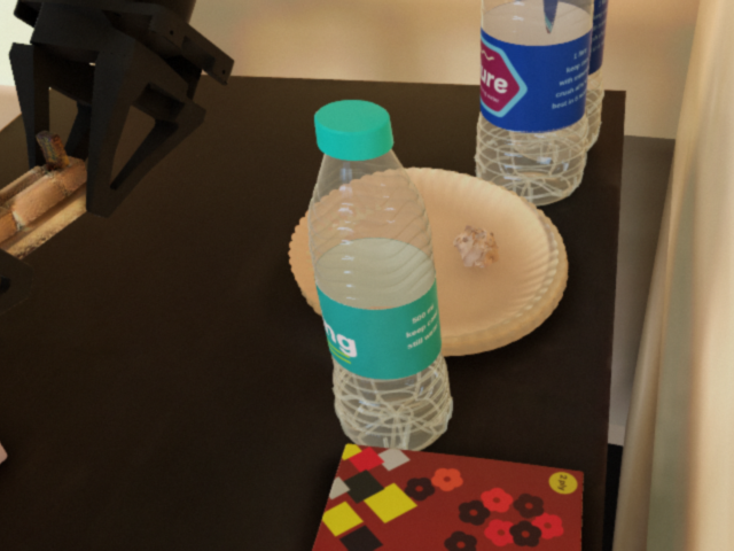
Question: So how far away from us is the crumpled tissue seen at (471, 245) in this picture, in millimetres?
Answer: 550 millimetres

Question: how far away is the fuse carrier seen at (7, 218) from the camera in this shot
[millimetres]
Answer: 371 millimetres

Question: How much deeper does the spot at pixel (606, 1) sit in the image than the spot at pixel (79, 40), in millimetres?
Answer: 224 millimetres

